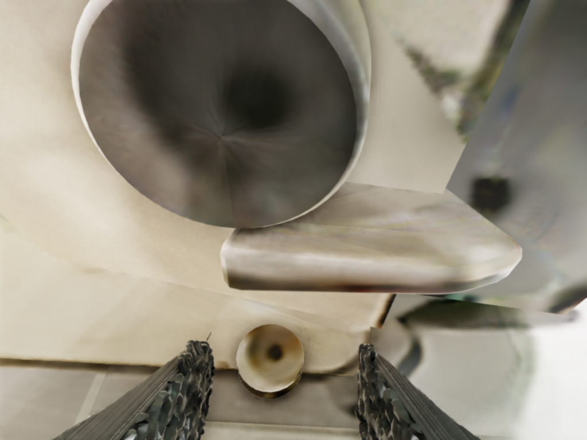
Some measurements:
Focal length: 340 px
What's the extra depth of the metal bobbin at (270, 345) beyond the surface at (147, 79) in cm? Just the number. Answer: 7.1
Tell me if the surface at (203, 175) is farther away than the surface at (573, 261). Answer yes or no. Answer: no
How far does the surface at (582, 200) lie from the point of view of this shot in cm? Just the number. Answer: 9.2
Measure the straight-line distance from the metal bobbin at (270, 345) to the surface at (582, 200). Report lengths in cm. Just the number. Answer: 10.5
